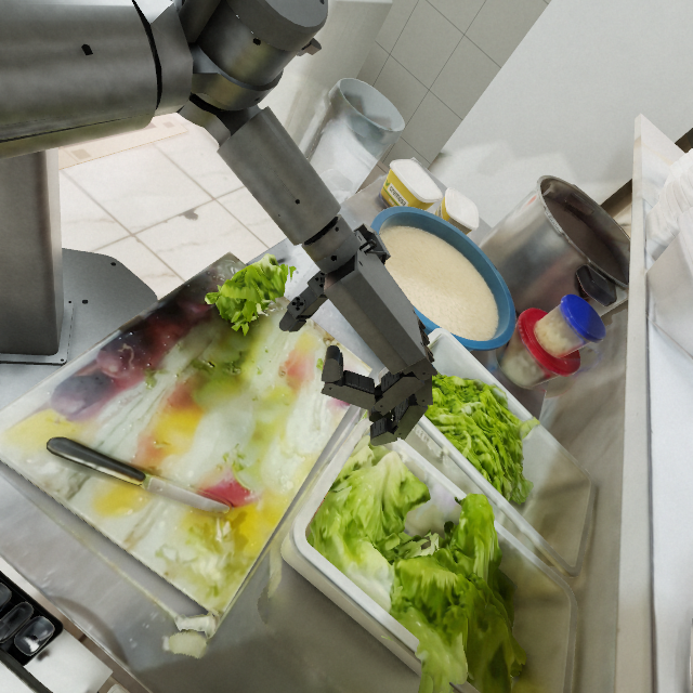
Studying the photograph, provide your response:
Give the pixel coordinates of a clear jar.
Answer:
[512,351]

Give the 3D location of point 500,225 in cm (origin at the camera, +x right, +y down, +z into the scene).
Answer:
(36.9, -28.8, 100.3)

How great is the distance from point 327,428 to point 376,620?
10.15 inches

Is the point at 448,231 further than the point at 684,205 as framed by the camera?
Yes

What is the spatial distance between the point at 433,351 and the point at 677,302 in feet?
1.143

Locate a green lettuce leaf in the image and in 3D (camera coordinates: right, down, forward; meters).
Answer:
(443, 614), at (0.096, 0.267, 0.418)

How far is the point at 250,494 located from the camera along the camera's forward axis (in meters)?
0.500

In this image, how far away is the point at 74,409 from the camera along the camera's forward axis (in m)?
0.458

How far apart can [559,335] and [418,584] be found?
0.543 meters

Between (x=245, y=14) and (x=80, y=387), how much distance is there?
16.48 inches

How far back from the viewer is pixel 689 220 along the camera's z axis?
414 mm

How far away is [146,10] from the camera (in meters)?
0.197

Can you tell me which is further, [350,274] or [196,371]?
[196,371]

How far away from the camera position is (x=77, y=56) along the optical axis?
0.174 meters

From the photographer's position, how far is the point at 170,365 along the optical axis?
0.537 metres

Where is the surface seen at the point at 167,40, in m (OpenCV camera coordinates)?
(-0.088, -0.149, 0.205)

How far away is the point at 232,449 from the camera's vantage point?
0.517m

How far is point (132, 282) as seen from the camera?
1.124 metres

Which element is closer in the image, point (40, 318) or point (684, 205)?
point (684, 205)
